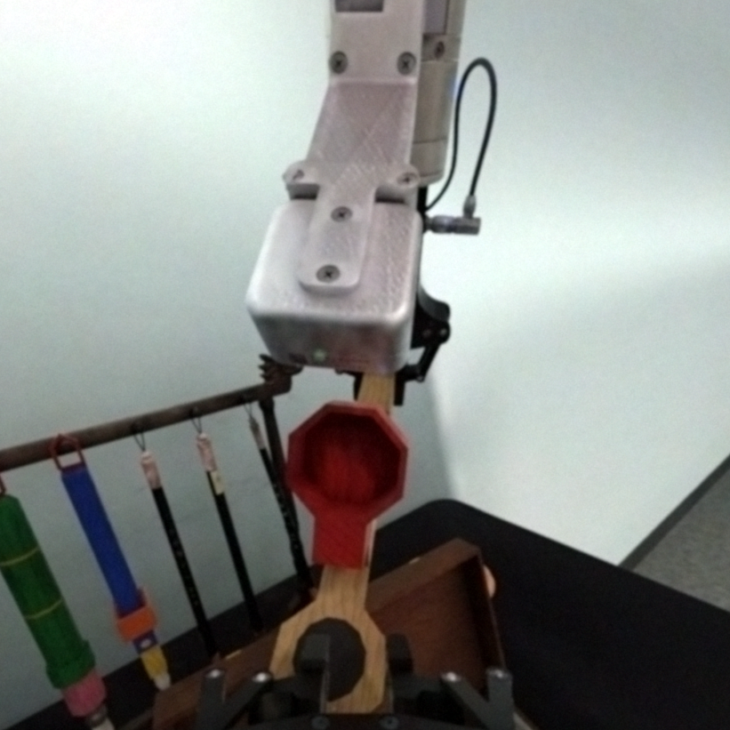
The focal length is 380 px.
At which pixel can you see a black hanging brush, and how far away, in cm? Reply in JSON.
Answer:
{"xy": [244, 584], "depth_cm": 29.4}

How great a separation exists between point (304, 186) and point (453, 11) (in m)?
0.106

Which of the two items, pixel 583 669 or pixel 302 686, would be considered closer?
pixel 302 686

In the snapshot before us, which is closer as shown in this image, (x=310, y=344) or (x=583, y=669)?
(x=310, y=344)

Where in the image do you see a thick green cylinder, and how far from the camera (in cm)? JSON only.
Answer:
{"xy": [12, 534], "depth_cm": 20.9}

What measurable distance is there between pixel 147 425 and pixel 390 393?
0.180 m

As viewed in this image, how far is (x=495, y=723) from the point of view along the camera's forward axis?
0.257ft

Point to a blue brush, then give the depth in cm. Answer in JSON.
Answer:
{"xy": [124, 597], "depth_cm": 24.2}

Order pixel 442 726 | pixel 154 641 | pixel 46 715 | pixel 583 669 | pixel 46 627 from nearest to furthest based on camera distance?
pixel 442 726 < pixel 46 627 < pixel 154 641 < pixel 583 669 < pixel 46 715

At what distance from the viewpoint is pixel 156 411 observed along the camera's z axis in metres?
0.276

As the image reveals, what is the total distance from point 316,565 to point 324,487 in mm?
515

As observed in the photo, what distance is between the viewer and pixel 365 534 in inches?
5.71

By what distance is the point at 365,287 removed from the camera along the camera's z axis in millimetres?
95

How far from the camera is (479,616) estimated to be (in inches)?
12.58

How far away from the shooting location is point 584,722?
29.5 centimetres

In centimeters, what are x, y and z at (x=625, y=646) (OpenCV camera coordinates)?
(28.0, 31.0, 36.2)

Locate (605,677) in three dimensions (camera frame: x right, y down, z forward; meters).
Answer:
(0.242, 0.320, 0.332)

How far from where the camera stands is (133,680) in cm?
40.8

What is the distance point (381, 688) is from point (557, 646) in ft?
1.188

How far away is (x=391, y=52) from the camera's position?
0.443ft
